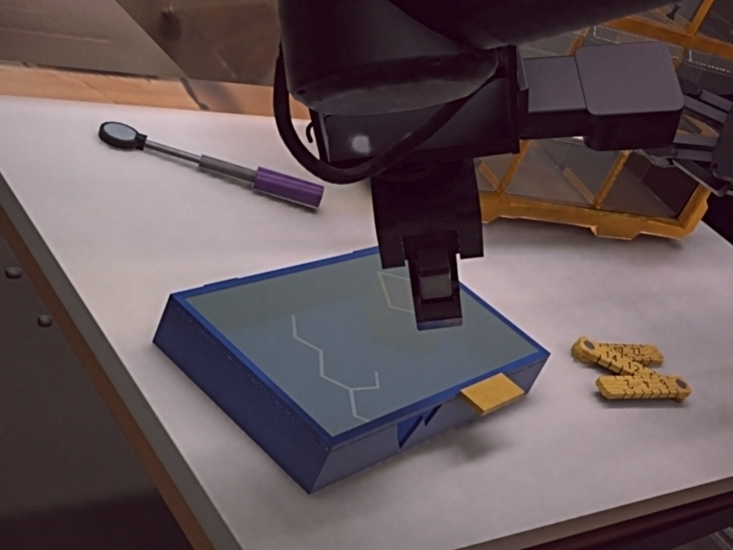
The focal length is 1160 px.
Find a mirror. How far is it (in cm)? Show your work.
Pixel: (280, 187)
Edges: (98, 129), (321, 198)
Span in pixels = √((321 − 98)² + (198 − 129)²) = 233 px
Actual span ≈ 18.4 cm
Depth = focal length × actual span ÷ span in pixels = 1160 × 18.4 ÷ 233 = 91.6 cm
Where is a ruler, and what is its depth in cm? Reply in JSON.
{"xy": [629, 356], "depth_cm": 94.1}
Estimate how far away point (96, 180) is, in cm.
85.7
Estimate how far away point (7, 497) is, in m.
1.408
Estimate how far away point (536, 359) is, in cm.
80.9
